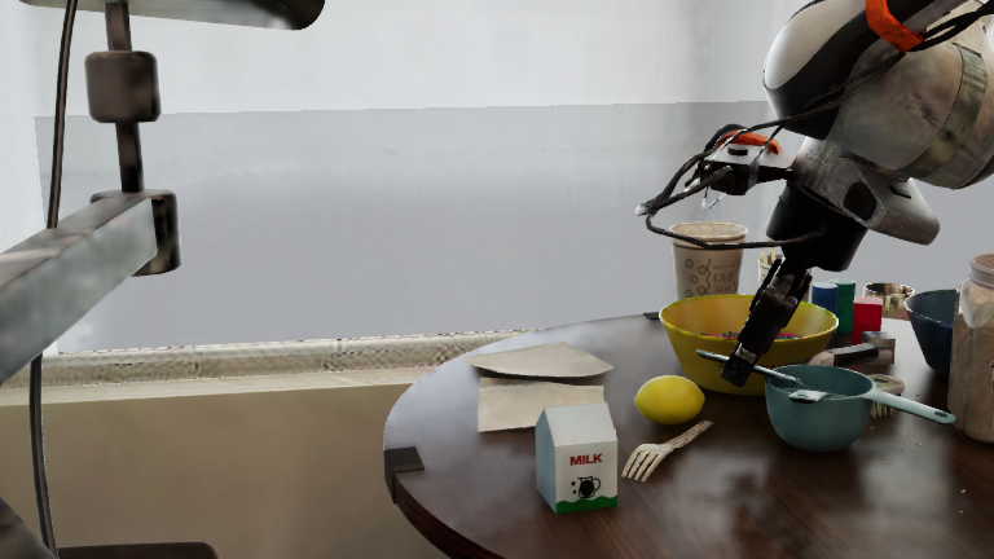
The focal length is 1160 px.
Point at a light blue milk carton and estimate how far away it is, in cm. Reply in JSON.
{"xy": [572, 474], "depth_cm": 87.4}
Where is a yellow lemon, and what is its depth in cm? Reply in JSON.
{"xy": [689, 397], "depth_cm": 104.0}
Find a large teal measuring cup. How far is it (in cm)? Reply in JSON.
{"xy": [813, 426], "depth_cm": 96.4}
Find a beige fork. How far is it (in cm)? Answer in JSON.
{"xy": [659, 449], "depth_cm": 96.3}
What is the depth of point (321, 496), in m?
1.820
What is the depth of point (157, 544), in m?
1.508
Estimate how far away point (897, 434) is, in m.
1.029
